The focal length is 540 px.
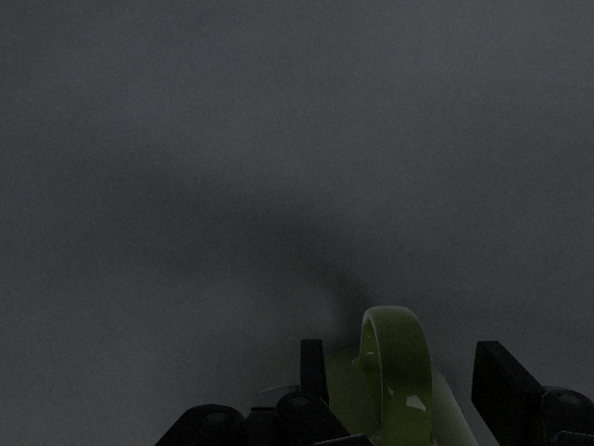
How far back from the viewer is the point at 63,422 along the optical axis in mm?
262

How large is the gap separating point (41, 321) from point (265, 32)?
6.39 inches

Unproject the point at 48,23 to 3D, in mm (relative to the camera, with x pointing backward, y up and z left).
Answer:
(-220, 76, 96)

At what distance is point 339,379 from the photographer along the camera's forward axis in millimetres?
226

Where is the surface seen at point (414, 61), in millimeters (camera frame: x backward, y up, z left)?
(-221, 65, -48)

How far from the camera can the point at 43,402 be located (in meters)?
0.259

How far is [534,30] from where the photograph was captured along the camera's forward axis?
21.7 cm

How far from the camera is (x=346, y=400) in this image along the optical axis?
208 millimetres

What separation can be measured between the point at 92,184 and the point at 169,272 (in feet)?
0.162

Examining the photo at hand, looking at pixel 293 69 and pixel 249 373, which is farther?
pixel 249 373

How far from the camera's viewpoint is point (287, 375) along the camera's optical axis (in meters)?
0.255

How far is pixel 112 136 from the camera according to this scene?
0.229m

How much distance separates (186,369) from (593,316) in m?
0.196

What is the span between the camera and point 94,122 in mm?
228

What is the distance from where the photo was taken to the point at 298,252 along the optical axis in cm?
24.0

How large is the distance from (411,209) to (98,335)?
155 millimetres

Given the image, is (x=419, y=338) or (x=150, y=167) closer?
(x=419, y=338)

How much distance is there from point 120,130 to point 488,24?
0.508ft

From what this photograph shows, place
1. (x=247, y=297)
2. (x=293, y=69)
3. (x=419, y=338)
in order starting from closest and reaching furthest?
(x=419, y=338) → (x=293, y=69) → (x=247, y=297)

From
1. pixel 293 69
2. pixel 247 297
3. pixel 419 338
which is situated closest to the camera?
pixel 419 338

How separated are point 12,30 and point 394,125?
0.507 ft

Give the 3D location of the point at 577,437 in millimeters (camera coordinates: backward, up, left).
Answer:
(-96, -41, -53)
